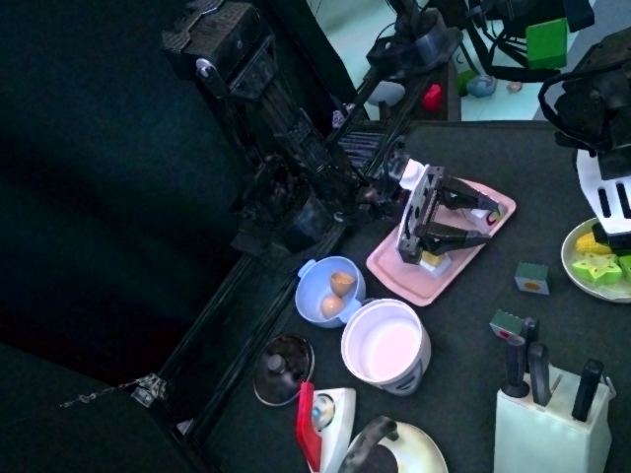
<question>What's the 3D distance the smoked pot lid at 283,387 to the kitchen knife at 539,348 in millimeters?</question>
<answer>413</answer>
<question>What's the camera depth reading for the smoked pot lid at 283,387 in millimeters?</question>
<answer>635</answer>
<question>Which one is more in the foreground, point 209,82 or the kitchen knife at 539,348?</question>
<answer>kitchen knife at 539,348</answer>
<question>How far into the scene is point 419,121, counting from the camera in millimeters?</question>
<answer>856</answer>
<question>Assess if point 208,445 is at a larger distance from the camera than point 251,313. (yes/no)</question>
<answer>No</answer>
<question>How far off is point 18,170 from whoever took this picture in millimeters?</question>
<answer>599</answer>
<question>What is the distance between the camera and point 629,155 in millimeters?</question>
<answer>359</answer>
